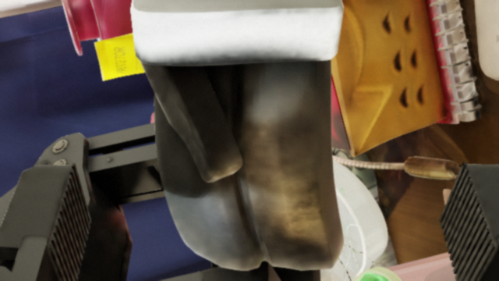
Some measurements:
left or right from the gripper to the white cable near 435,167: Right
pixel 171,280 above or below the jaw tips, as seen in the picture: Below
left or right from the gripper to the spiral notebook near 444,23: Right
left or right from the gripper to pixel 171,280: Left
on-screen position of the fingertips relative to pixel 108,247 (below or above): Above
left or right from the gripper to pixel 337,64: Right
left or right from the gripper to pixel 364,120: Right
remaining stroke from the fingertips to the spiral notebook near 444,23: 19.0 centimetres
